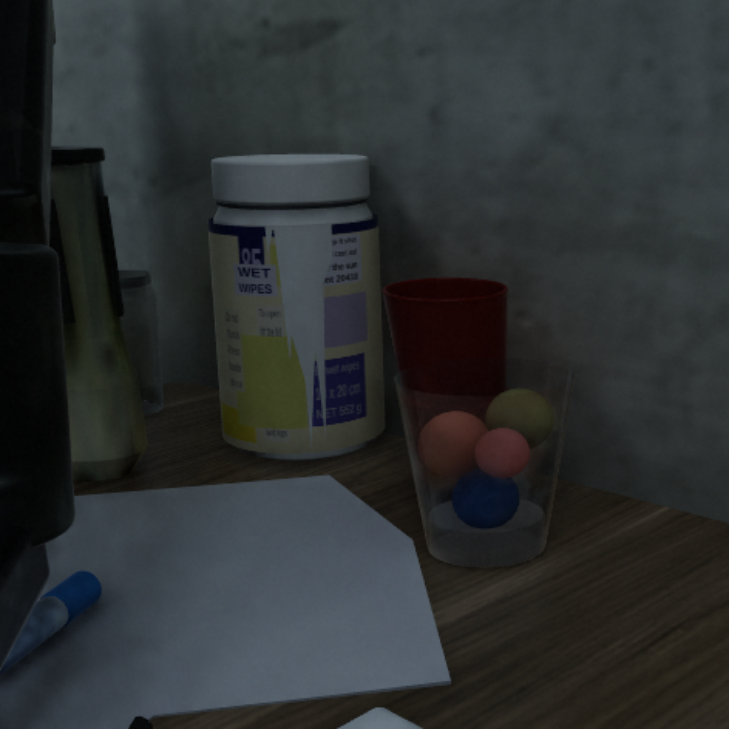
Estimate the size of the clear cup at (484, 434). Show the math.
Real size ≈ 12.0 cm
Edge pixels: (484, 358), (484, 567)
Size in pixels = 567 - 358 = 209 px
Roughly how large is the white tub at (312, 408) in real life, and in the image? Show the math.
Real size ≈ 20.6 cm
Edge pixels: (289, 154), (304, 460)
Size in pixels = sqrt((304 - 289)^2 + (460 - 154)^2) = 306 px
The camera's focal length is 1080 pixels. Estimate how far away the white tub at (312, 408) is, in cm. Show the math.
Distance from the camera = focal length * real size / size in pixels = 1080 * 20.6 / 306 = 72.7 cm
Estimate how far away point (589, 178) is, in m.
0.656
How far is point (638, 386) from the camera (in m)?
0.659
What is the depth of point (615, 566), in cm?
57.4
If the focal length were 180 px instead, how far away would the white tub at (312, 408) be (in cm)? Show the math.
Distance from the camera = focal length * real size / size in pixels = 180 * 20.6 / 306 = 12.1 cm
